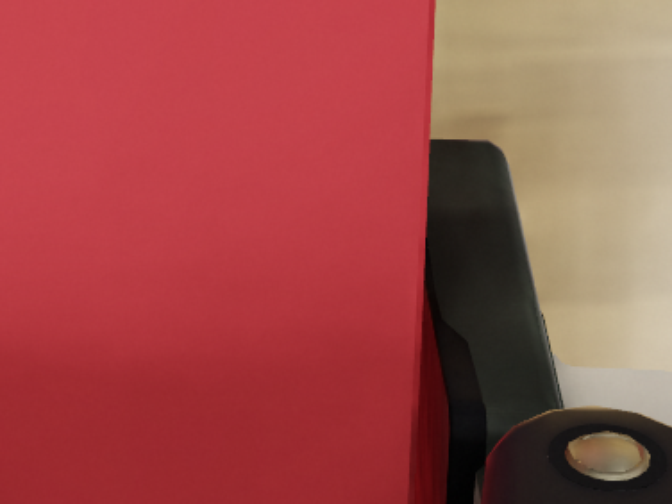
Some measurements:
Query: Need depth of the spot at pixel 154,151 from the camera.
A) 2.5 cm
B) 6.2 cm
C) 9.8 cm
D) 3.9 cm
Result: C
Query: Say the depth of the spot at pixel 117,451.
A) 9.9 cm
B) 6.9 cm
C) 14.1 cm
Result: A
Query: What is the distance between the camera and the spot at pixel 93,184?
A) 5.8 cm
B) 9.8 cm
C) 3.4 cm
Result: B
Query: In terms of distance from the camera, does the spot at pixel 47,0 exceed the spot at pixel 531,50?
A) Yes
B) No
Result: B
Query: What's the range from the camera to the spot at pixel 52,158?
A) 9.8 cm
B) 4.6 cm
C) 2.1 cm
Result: A
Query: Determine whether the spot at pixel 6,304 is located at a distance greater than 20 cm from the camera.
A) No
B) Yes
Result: A
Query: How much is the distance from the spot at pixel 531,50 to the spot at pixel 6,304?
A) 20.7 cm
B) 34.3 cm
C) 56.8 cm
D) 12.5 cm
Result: D
